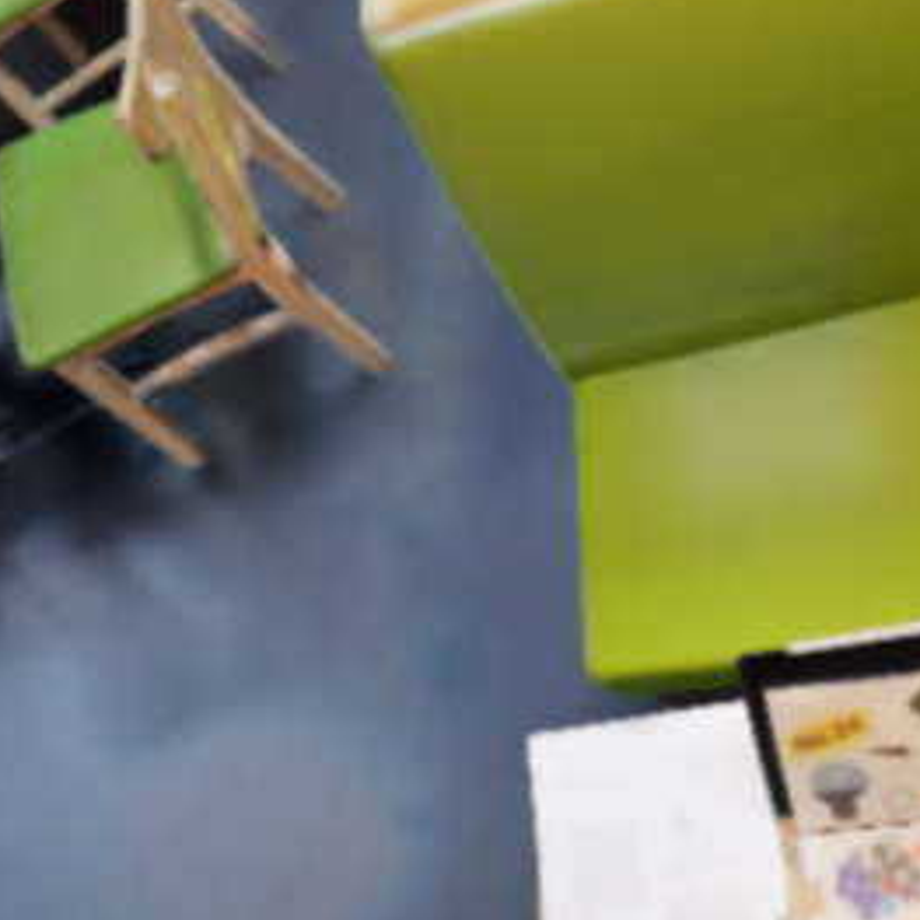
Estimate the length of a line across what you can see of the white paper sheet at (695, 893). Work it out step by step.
True size ≈ 20.8 cm
Edge pixels: (546, 918), (786, 878)
Size in pixels = sqrt((786 - 546)^2 + (918 - 878)^2) = 243 px
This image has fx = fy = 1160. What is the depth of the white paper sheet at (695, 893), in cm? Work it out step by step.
Depth = focal length * true size / size in pixels = 1160 * 20.8 / 243 = 99.3 cm
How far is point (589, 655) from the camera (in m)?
1.368
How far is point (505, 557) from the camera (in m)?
1.927
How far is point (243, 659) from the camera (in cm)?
203.5
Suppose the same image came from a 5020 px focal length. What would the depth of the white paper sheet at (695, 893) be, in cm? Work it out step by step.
Depth = focal length * true size / size in pixels = 5020 * 20.8 / 243 = 429.7 cm
